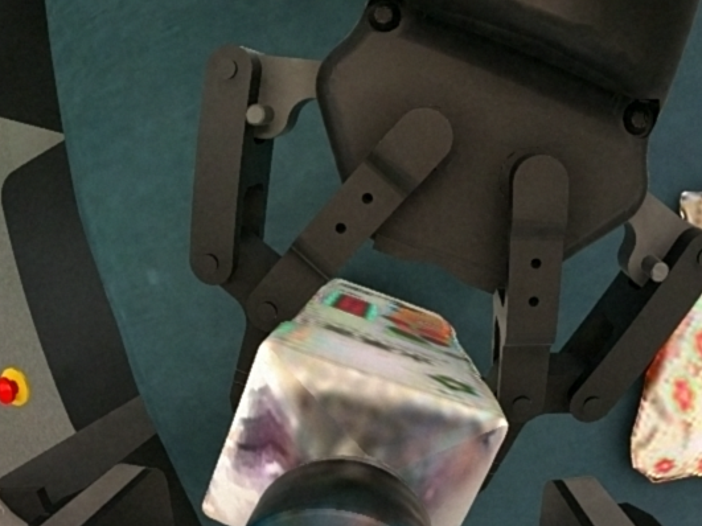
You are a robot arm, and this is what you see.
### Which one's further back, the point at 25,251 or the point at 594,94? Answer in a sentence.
I'd go with the point at 25,251.

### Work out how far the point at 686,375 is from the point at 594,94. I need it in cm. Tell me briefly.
~18.0 centimeters

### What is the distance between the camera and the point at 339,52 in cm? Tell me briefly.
11.1 centimeters or so.

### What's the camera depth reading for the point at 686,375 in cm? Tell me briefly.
Approximately 21.0 centimeters.

